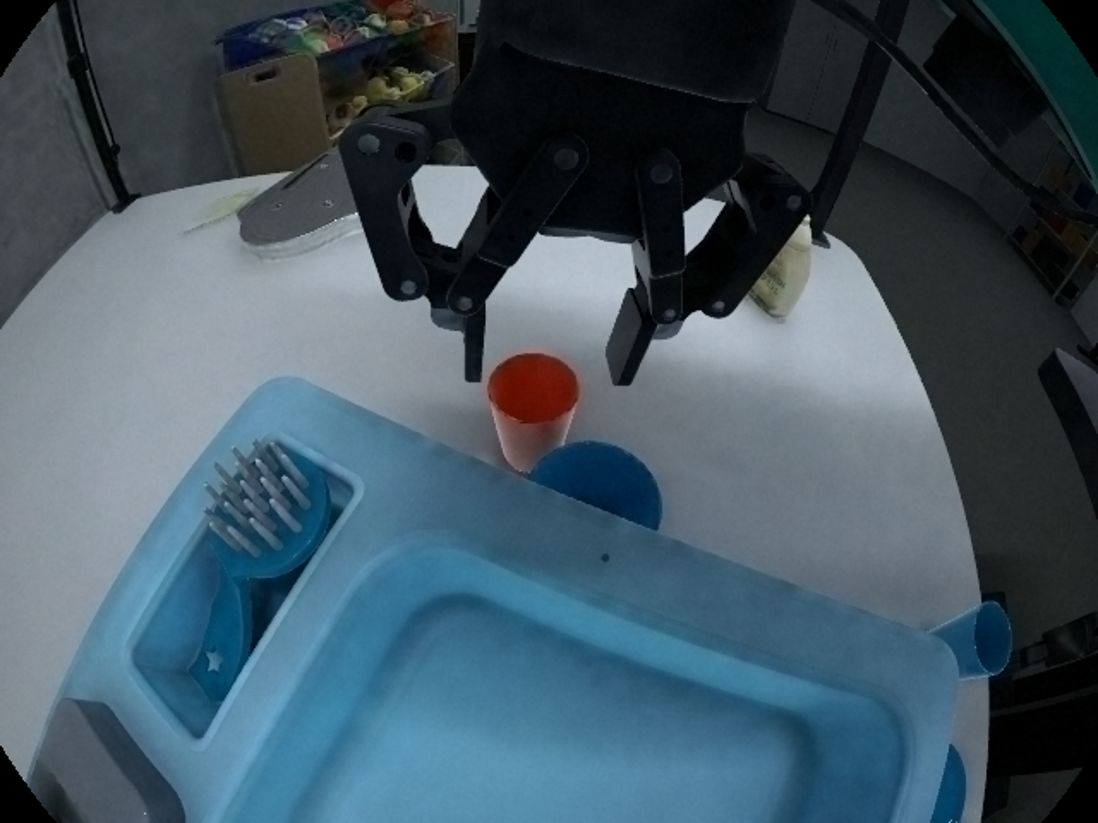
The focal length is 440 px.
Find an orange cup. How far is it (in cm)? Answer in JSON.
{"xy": [525, 407], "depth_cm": 23.4}
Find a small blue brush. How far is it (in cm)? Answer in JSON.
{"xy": [278, 487], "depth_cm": 10.7}
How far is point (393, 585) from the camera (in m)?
0.12
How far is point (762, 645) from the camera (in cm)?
9.3
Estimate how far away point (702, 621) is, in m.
0.10
